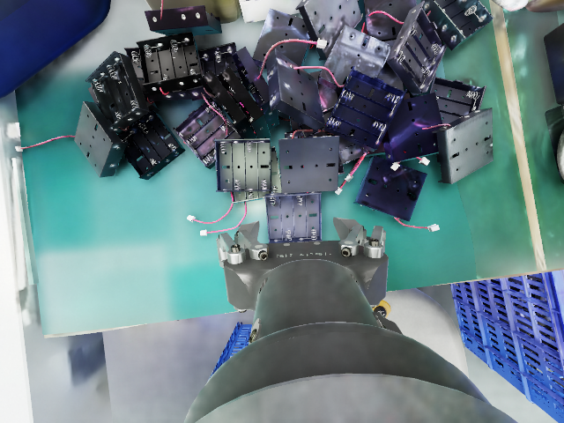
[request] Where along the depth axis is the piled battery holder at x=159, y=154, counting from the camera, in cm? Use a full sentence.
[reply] From the lens, the piled battery holder at x=159, y=154 is about 27.3 cm away.
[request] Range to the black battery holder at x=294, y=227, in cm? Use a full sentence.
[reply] Looking through the camera, the black battery holder at x=294, y=227 is about 25.7 cm away.
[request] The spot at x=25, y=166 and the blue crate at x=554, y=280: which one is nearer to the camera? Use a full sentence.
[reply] Looking at the spot at x=25, y=166 and the blue crate at x=554, y=280, the camera sits closer to the spot at x=25, y=166.
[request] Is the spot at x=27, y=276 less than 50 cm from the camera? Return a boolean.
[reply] True
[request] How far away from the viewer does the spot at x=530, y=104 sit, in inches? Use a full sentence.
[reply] The camera is separated from the spot at x=530, y=104 by 9.9 in.
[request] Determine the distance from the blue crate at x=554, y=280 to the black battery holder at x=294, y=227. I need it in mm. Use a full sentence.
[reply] The black battery holder at x=294, y=227 lies at a distance from the blue crate at x=554, y=280 of about 475 mm.
